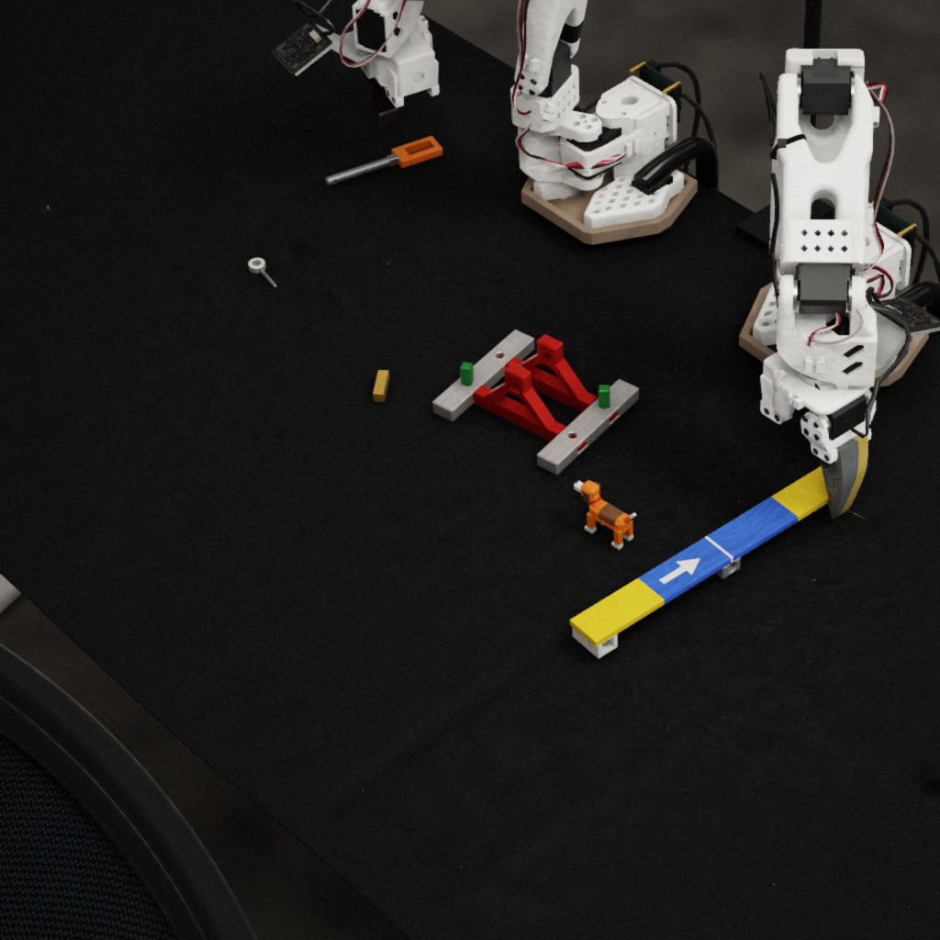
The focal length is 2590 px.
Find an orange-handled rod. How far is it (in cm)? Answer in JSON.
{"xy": [399, 157], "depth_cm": 202.1}
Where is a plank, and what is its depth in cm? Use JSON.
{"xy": [747, 532], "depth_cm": 168.5}
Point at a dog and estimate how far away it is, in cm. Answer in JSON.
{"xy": [621, 531], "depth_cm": 169.6}
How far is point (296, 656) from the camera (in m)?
1.651
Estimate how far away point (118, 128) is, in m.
2.080
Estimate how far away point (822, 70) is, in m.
1.650
